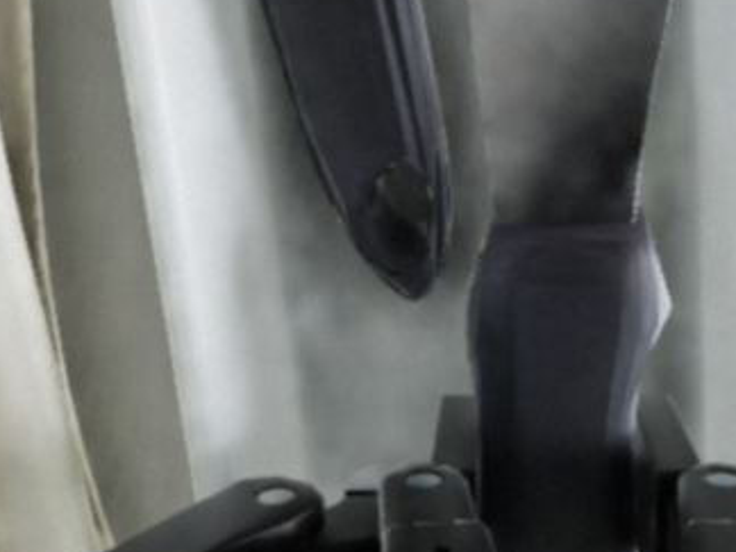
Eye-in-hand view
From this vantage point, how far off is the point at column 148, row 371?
22.3 cm
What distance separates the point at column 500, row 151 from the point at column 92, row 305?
10.1 cm
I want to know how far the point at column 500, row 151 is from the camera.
15.4 cm
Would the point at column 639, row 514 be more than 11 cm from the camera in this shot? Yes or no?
Yes
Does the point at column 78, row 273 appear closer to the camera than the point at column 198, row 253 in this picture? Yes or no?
No
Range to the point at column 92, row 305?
22.0 cm
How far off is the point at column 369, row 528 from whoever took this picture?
14.4 cm
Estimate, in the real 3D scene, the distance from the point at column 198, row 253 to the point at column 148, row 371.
6.0 cm
